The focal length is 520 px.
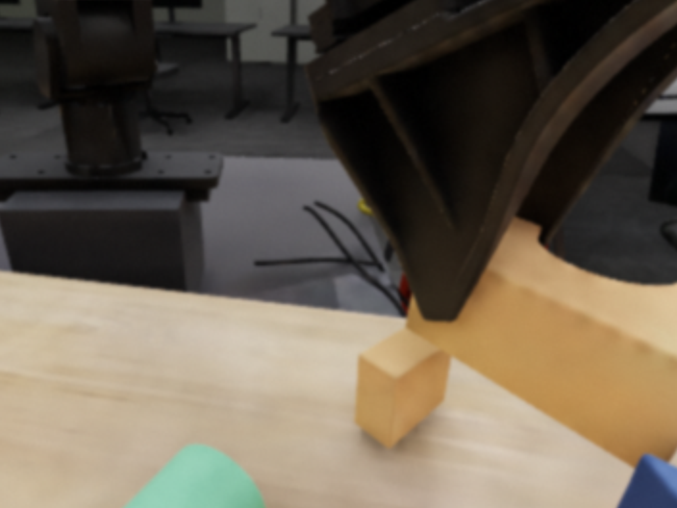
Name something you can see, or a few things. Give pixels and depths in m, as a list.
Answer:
- orange block (560, 337): 0.140 m

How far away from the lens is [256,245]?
63.8cm

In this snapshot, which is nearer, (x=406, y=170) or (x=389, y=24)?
(x=389, y=24)

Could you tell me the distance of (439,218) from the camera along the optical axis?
149mm

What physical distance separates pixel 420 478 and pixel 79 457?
0.422 feet

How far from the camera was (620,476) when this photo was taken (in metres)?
0.206

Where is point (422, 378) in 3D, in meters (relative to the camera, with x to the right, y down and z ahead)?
(0.031, 0.047, 0.201)

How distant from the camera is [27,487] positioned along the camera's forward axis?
0.581 ft

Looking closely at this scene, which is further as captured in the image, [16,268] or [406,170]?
[16,268]

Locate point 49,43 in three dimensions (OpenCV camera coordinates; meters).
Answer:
(-0.203, -0.148, 0.341)

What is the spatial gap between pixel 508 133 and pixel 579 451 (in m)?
0.149

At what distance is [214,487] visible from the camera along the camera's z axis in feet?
0.475

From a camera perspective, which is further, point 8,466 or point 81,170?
point 81,170

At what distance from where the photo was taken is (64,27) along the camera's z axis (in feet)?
1.086

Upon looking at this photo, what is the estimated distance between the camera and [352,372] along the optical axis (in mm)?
244

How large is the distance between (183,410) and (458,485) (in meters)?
0.112

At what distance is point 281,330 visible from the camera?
0.268 meters
